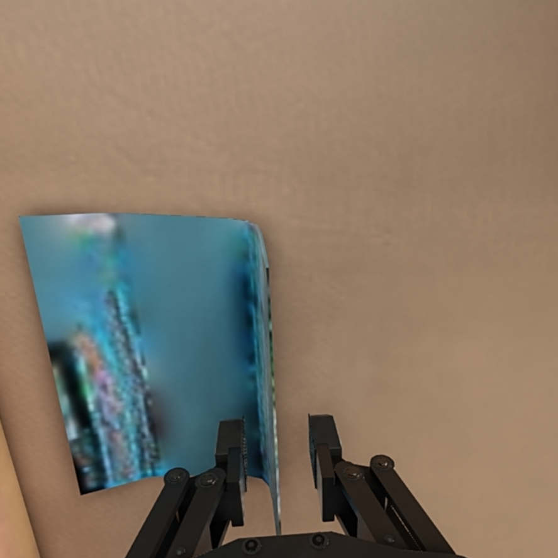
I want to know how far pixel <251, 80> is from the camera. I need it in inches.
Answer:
Approximately 6.1 inches.
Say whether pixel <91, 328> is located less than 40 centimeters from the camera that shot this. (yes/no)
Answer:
Yes.
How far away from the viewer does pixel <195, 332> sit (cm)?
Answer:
Approximately 18.4 centimeters.
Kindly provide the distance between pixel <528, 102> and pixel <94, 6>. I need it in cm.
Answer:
Approximately 14.2 centimeters.
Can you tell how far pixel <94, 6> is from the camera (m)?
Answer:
Approximately 0.144 meters.
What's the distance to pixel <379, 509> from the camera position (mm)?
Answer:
Approximately 133 millimeters.
